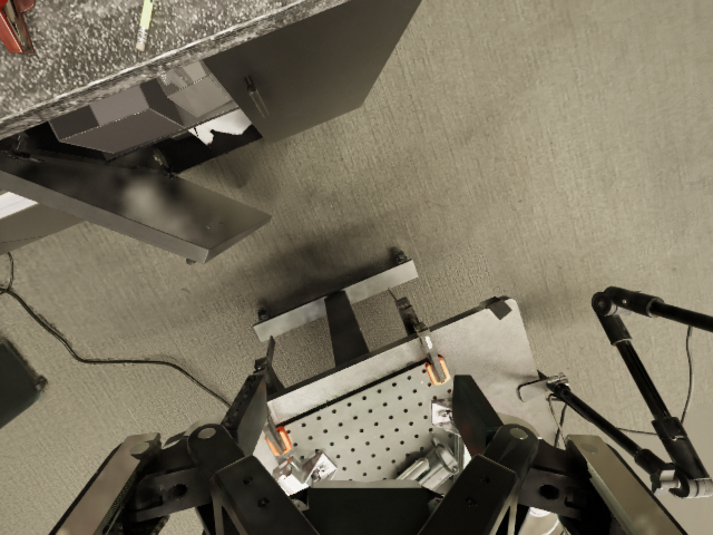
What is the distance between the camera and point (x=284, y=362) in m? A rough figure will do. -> Roughly 1.33 meters.
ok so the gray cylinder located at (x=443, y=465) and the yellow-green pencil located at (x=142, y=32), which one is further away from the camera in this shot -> The gray cylinder is deeper.
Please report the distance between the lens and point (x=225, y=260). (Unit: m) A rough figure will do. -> That's 1.23 meters.
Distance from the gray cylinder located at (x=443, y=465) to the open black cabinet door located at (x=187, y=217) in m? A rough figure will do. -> Estimated: 0.55 meters.
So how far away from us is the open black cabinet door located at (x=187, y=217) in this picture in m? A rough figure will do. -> Depth: 0.54 meters.
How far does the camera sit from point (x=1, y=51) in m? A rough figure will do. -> Point (x=1, y=51) sits about 0.32 meters away.
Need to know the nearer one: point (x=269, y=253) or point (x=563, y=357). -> Point (x=269, y=253), by the look of it.
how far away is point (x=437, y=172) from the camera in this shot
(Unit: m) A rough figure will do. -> I'd estimate 1.26 meters.
